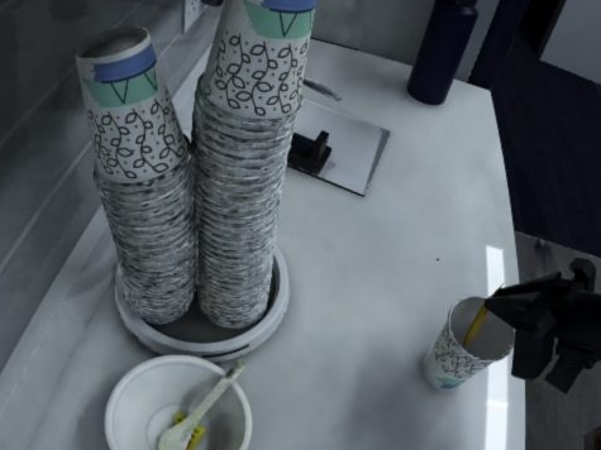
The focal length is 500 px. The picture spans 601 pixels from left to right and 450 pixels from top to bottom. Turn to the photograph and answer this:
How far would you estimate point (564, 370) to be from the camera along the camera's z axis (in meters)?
0.466

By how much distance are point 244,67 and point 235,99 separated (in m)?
0.027

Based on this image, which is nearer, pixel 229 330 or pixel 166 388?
pixel 166 388

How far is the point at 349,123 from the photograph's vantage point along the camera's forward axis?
0.944 metres

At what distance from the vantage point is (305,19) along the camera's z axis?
1.108 ft

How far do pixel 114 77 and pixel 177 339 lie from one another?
346 mm

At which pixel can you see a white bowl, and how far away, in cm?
(128, 412), 50.9 cm

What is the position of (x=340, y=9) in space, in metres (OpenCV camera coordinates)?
(0.101, -0.499, 1.099)

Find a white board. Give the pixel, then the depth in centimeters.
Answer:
(354, 142), 90.8 centimeters

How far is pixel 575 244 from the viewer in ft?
6.991

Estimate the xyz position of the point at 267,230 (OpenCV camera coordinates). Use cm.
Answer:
(-3.2, 0.6, 49.1)

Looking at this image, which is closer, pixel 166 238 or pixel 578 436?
pixel 166 238

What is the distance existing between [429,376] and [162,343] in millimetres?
336

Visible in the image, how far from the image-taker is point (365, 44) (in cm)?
115.5

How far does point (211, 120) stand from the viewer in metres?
0.384

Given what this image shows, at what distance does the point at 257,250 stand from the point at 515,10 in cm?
89.4

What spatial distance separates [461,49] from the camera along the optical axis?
948mm

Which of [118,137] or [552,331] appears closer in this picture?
[118,137]

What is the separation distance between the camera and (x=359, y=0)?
1074 mm
